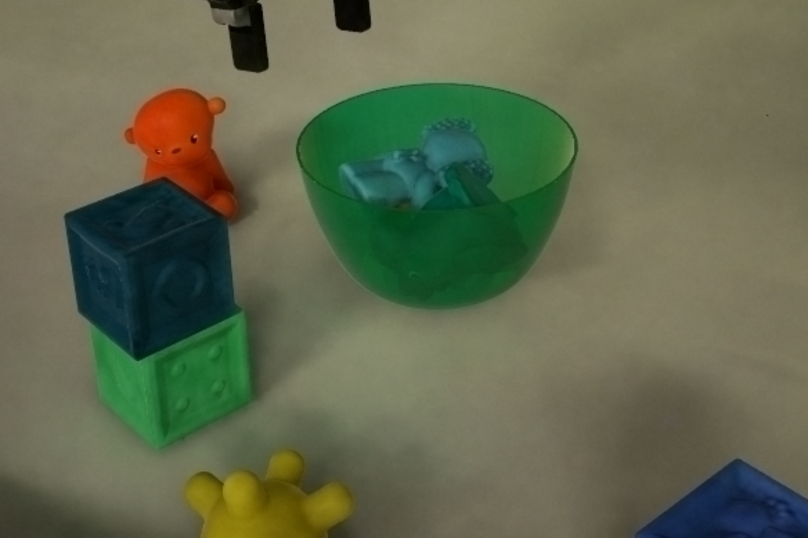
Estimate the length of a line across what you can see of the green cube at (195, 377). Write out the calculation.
True size ≈ 7.6 cm
Edges: (98, 388), (250, 371)
Size in pixels = sqrt((250 - 98)^2 + (388 - 371)^2) = 153 px
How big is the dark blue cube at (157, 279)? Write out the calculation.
True size ≈ 7.5 cm
Edges: (124, 190), (181, 340)
Size in pixels = sqrt((181 - 124)^2 + (340 - 190)^2) = 160 px
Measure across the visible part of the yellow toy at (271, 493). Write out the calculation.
True size ≈ 6.9 cm
Edges: (184, 493), (352, 493)
Size in pixels = 352 - 184 = 168 px
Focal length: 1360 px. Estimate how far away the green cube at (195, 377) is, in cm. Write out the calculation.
Depth = focal length * true size / size in pixels = 1360 * 7.6 / 153 = 67.6 cm
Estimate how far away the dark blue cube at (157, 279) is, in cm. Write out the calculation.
Depth = focal length * true size / size in pixels = 1360 * 7.5 / 160 = 63.8 cm
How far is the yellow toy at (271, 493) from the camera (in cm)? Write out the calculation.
Depth = focal length * true size / size in pixels = 1360 * 6.9 / 168 = 55.9 cm
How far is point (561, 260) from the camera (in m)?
0.775
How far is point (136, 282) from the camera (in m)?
0.587
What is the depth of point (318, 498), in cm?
52.2
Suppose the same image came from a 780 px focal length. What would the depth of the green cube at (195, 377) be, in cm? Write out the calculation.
Depth = focal length * true size / size in pixels = 780 * 7.6 / 153 = 38.7 cm
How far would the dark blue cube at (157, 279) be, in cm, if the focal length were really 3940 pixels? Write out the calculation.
Depth = focal length * true size / size in pixels = 3940 * 7.5 / 160 = 184.7 cm
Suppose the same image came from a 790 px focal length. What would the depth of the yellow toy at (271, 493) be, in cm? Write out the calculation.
Depth = focal length * true size / size in pixels = 790 * 6.9 / 168 = 32.4 cm
